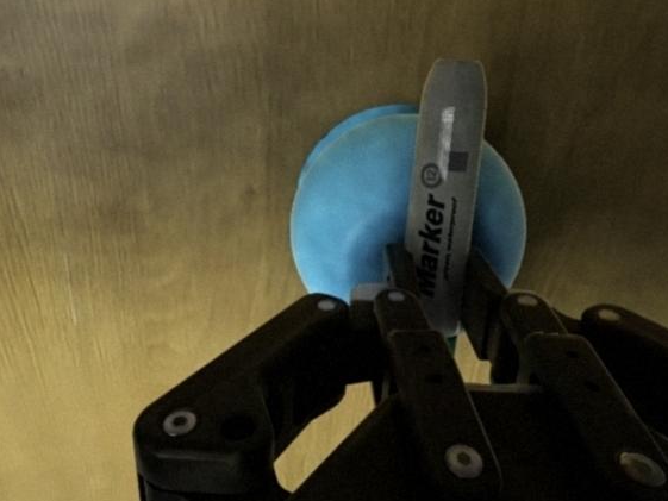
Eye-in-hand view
<question>If I'm looking through this camera, how far away is the marker @ x=439, y=151? Answer in a sentence.</question>
<answer>The camera is separated from the marker @ x=439, y=151 by 14 centimetres.</answer>
<question>distance camera the spot at x=525, y=338
Answer in a sentence.</question>
<answer>The spot at x=525, y=338 sits 11 centimetres from the camera.</answer>
<question>Which of the two, the spot at x=378, y=175 or the spot at x=37, y=382, is further from the camera? Answer in a sentence.</question>
<answer>Between the spot at x=37, y=382 and the spot at x=378, y=175, the one that lies farther from the camera is the spot at x=37, y=382.</answer>
<question>how far is the spot at x=378, y=175 from the marker @ x=439, y=151 in real life
Answer in a sentence.</question>
<answer>distance from the marker @ x=439, y=151 to the spot at x=378, y=175 is roughly 3 centimetres</answer>
<question>Is the spot at x=86, y=14 in excess of 40 centimetres from the lens?</question>
<answer>No.</answer>
<question>need distance the spot at x=86, y=14 to the spot at x=37, y=382
Answer in a sentence.</question>
<answer>Measured point to point, the spot at x=86, y=14 and the spot at x=37, y=382 are 21 centimetres apart.</answer>
